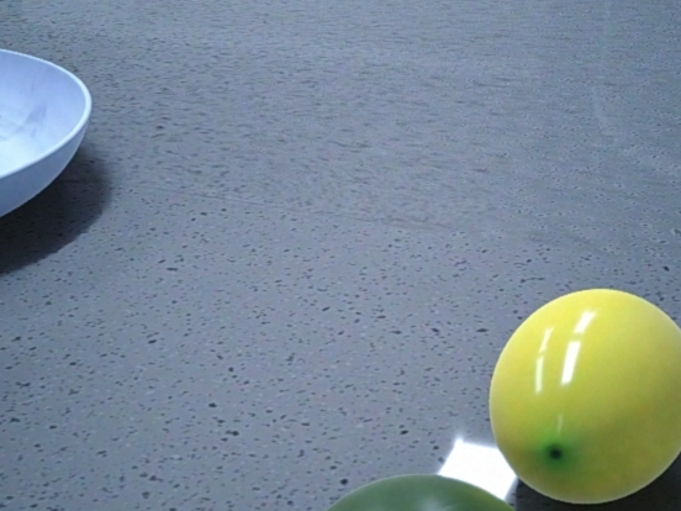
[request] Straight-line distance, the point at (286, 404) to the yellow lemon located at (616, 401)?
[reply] 5.0 in
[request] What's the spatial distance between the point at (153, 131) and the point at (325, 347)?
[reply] I get 9.0 in.
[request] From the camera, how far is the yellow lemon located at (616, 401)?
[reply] Close to 15.6 in.
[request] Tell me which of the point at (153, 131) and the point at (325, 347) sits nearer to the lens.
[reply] I'd say the point at (325, 347).
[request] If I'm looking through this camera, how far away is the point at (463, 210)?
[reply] It's roughly 24.7 in from the lens.
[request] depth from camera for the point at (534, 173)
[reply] It's roughly 26.2 in from the lens.
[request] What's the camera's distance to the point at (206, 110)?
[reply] Looks like 29.2 in.
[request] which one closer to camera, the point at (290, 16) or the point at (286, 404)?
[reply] the point at (286, 404)
